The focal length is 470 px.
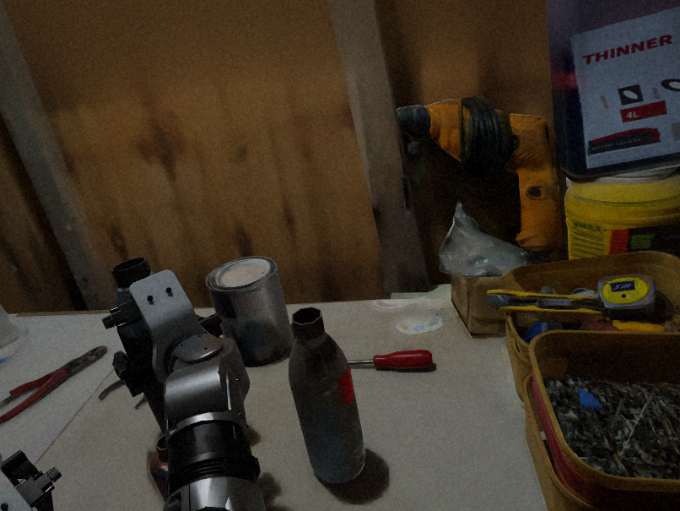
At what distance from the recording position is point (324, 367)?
443 millimetres

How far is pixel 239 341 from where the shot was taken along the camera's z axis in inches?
26.97

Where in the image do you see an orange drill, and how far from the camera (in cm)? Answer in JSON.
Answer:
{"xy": [539, 171], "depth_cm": 68.0}

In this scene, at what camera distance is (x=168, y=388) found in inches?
13.63

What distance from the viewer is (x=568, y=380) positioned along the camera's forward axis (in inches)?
19.47

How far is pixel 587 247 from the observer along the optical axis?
2.198 feet

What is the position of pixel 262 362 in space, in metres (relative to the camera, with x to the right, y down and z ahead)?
(-0.117, 0.160, 0.700)

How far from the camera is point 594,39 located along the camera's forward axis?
57.8 centimetres

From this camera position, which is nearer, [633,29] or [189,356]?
[189,356]

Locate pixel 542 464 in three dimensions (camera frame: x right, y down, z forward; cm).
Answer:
(18.3, 18.9, 44.6)

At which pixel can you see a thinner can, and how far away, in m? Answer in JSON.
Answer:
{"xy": [623, 58], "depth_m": 0.581}

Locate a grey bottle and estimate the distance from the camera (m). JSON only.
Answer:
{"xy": [342, 459], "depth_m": 0.487}

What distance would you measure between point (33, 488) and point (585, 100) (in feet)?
2.39

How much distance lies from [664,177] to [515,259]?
0.666 feet

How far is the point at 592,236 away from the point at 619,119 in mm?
150

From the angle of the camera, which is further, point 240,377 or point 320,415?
point 320,415

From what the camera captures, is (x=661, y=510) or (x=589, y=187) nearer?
(x=661, y=510)

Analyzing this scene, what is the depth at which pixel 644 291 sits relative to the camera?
1.890ft

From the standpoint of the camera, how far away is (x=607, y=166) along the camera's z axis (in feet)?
2.09

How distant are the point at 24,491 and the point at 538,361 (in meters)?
0.49
